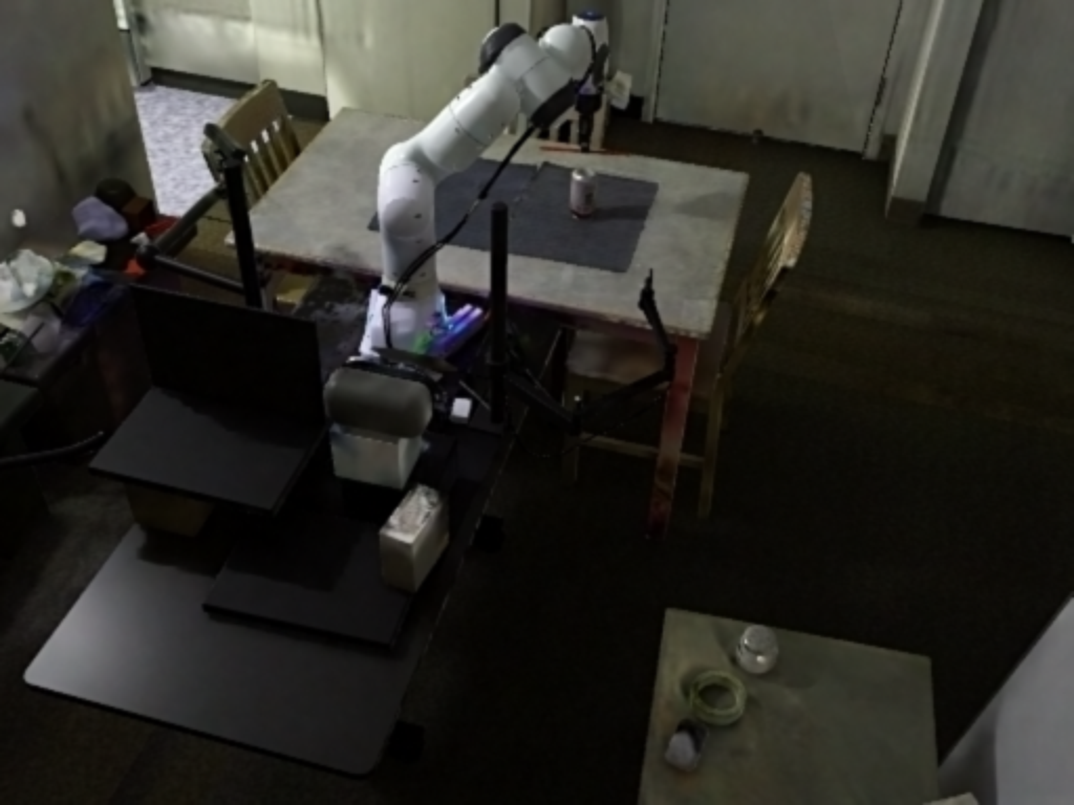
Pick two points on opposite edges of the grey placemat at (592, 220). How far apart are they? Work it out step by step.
Actual size ≈ 33.3 cm
Edges: (518, 206), (643, 230)
Apparent size = √((643 - 518)² + (230 - 206)²) = 127 px
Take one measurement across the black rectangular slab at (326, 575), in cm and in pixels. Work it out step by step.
Actual size ≈ 33.9 cm
Edges: (230, 555), (412, 594)
Apparent size = √((412 - 230)² + (594 - 555)²) = 186 px
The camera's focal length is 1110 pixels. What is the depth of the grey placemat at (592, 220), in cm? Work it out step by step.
Depth = focal length · actual size / apparent size = 1110 · 33.3 / 127 = 291.0 cm
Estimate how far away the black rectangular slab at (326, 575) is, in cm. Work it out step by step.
Depth = focal length · actual size / apparent size = 1110 · 33.9 / 186 = 202.3 cm
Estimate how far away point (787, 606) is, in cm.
288.7
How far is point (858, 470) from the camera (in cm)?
327.7
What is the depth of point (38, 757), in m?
2.490
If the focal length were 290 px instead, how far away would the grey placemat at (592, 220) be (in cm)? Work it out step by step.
Depth = focal length · actual size / apparent size = 290 · 33.3 / 127 = 76.0 cm
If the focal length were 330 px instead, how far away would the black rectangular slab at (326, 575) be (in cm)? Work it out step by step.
Depth = focal length · actual size / apparent size = 330 · 33.9 / 186 = 60.1 cm
